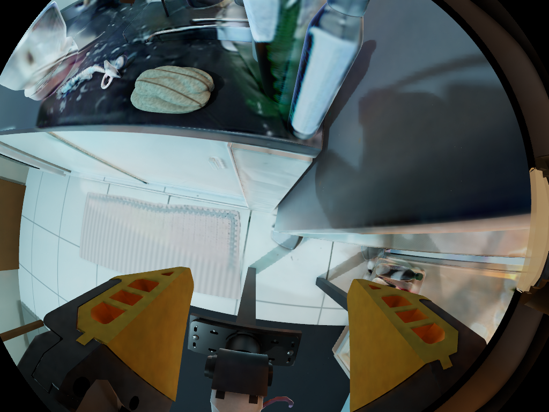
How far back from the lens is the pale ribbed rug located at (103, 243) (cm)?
99.6 centimeters
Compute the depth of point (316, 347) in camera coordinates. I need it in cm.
104.1 centimeters
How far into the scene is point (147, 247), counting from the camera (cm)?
102.7 centimeters
